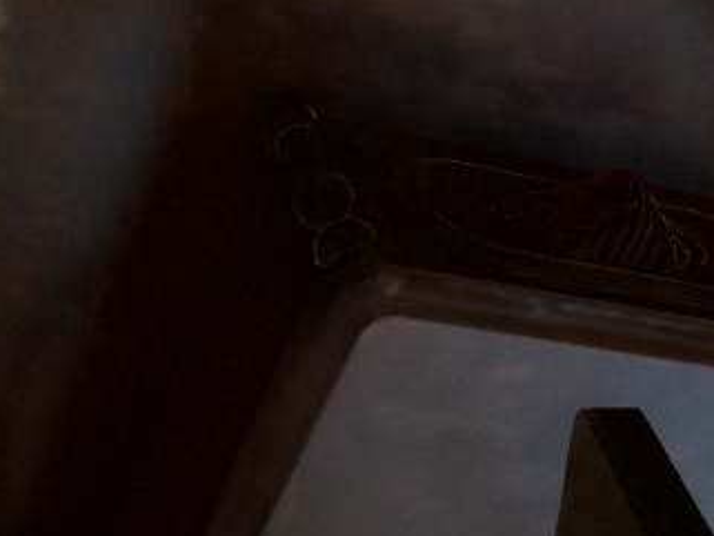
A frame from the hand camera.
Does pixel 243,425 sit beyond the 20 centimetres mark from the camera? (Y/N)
Y
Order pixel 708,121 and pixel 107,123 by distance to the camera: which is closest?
pixel 107,123
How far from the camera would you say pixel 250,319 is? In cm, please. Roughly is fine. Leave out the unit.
44
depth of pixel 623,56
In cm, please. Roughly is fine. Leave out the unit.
48
